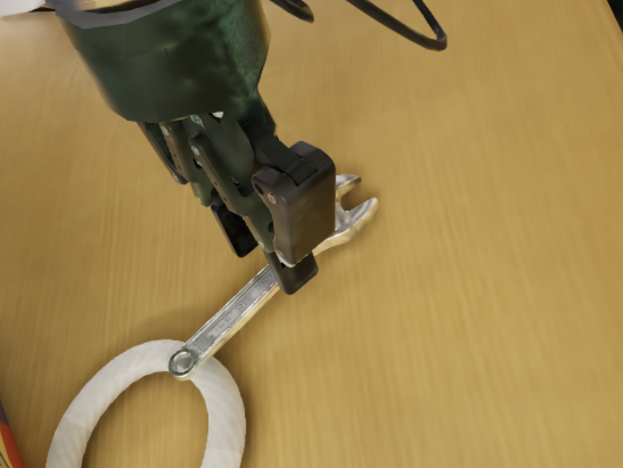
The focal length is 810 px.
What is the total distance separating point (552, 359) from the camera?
0.36 m

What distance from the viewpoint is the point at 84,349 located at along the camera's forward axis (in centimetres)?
47.9

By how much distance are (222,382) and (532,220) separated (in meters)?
0.17

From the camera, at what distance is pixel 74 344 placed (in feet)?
1.59

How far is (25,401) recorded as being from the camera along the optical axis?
476 mm

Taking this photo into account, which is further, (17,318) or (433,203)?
(17,318)

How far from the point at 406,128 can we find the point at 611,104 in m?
0.11

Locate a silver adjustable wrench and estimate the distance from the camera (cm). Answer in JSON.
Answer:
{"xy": [204, 345], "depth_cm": 41.7}

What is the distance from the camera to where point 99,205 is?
1.787 ft

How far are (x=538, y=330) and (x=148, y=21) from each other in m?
0.22

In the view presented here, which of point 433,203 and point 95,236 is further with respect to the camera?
point 95,236

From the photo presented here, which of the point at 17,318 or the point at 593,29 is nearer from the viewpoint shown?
the point at 593,29

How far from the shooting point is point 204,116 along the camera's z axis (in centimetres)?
32.8

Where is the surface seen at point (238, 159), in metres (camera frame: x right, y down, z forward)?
(-0.030, -0.030, 0.332)

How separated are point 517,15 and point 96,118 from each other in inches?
12.17

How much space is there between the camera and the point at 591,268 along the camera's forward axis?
0.38 metres

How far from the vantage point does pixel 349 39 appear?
1.742ft

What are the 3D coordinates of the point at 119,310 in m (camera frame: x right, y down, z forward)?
(-0.116, 0.046, 0.485)
